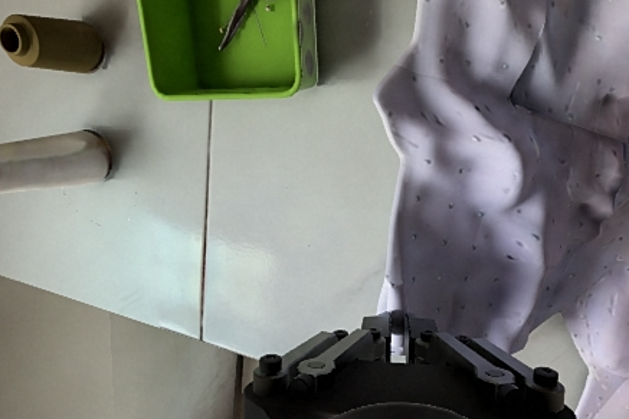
Prompt: How much more must the gripper move forward for its fingers to be level with the small dark scissors in cm? A rough figure will do.
Response: 12 cm

Prompt: How much more must the gripper move forward for its fingers to be level with the olive thread spool in cm? A rough figure will do.
Response: 10 cm

Prompt: How much more must the gripper move forward for its fingers to be level with the white thread cone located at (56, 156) in cm? A rough figure will do.
Response: 12 cm

Prompt: In the wrist image, what vertical offset does the small dark scissors have from the end effector's pointing axis in cm? A rough figure will do.
Response: up by 19 cm

Prompt: Looking at the gripper, is the white thread cone off to its left or its right?
Response: left

Prompt: vertical distance from gripper axis to the olive thread spool (tool frame) in cm? A rough figure will do.
Response: up by 18 cm

Prompt: left or right for the olive thread spool
Response: left

